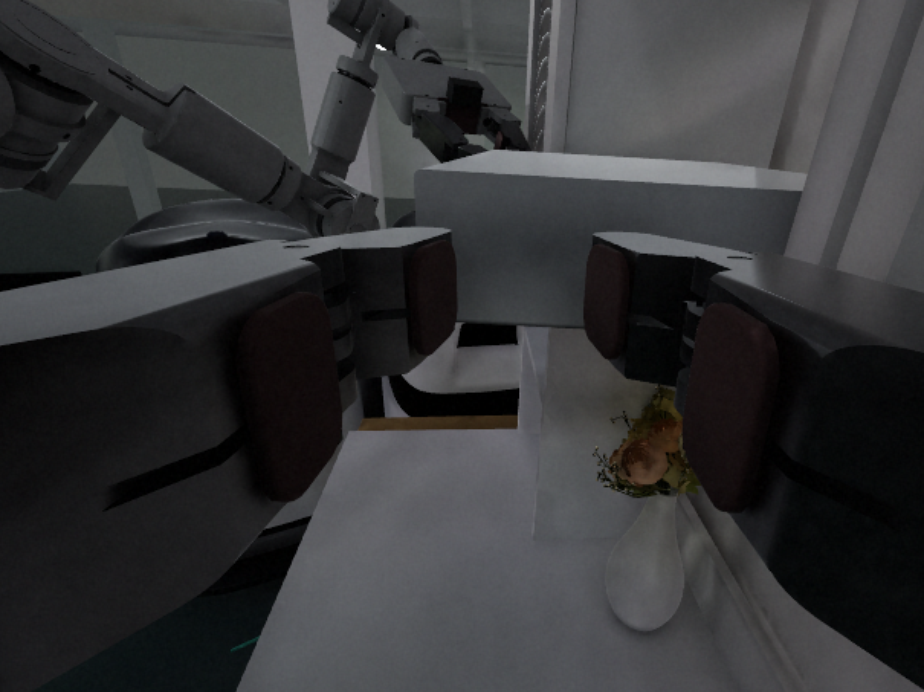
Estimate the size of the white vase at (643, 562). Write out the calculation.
Real size ≈ 16.0 cm
Opposite edges: (641, 513), (647, 630)
Apparent size = sqrt((647 - 641)^2 + (630 - 513)^2) = 117 px
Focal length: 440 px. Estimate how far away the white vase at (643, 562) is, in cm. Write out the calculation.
Depth = focal length * real size / apparent size = 440 * 16.0 / 117 = 60.2 cm
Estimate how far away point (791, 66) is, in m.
0.476
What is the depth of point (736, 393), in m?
0.062
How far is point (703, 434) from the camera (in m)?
0.073
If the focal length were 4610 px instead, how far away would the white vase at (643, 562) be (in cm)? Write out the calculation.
Depth = focal length * real size / apparent size = 4610 * 16.0 / 117 = 630.4 cm
